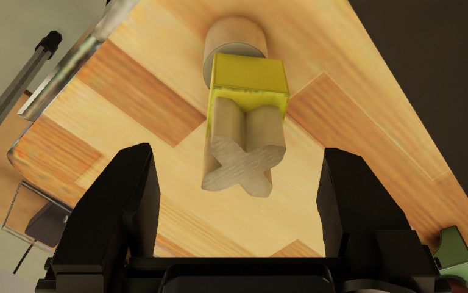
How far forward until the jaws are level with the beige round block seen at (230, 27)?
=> 0.073 meters
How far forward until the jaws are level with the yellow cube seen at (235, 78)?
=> 0.037 meters
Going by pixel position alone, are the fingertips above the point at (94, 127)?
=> no
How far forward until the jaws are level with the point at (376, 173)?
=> 0.088 meters
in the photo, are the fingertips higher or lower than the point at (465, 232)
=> higher
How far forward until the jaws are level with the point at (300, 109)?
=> 0.088 meters
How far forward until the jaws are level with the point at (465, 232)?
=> 0.088 meters
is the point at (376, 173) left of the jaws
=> no
